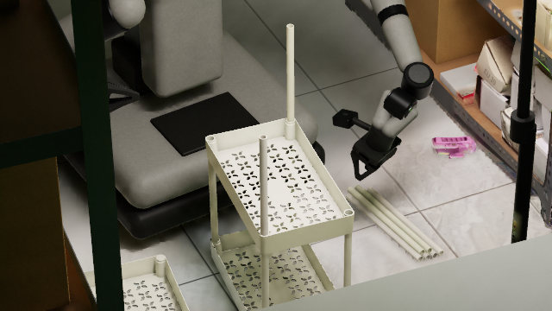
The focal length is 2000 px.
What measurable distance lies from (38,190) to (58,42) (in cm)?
21.3

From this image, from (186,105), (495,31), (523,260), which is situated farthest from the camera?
(495,31)

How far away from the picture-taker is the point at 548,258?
8.994ft

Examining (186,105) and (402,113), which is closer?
(402,113)

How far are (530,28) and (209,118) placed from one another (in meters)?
1.348

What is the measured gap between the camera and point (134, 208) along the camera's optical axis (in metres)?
4.289

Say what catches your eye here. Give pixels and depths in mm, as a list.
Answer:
- cream plastic pole [365, 194]: 4449 mm
- tray [157, 267]: 4254 mm
- black tripod stand [523, 128]: 3269 mm
- cream rack [293, 138]: 4190 mm

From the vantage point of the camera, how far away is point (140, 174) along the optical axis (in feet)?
13.935

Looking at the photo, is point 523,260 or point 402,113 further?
point 402,113

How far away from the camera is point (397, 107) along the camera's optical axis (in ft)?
13.629

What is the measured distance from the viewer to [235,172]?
13.479 feet

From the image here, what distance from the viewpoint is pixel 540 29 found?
423.6 cm

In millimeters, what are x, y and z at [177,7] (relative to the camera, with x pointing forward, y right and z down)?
(4225, -208, -312)

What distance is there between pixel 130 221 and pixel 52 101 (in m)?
1.765

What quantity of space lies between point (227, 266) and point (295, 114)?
0.376 meters

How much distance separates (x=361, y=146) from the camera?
13.793 ft

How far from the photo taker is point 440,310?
8.728ft

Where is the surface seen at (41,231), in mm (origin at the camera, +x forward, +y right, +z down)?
(2754, -322, 105)
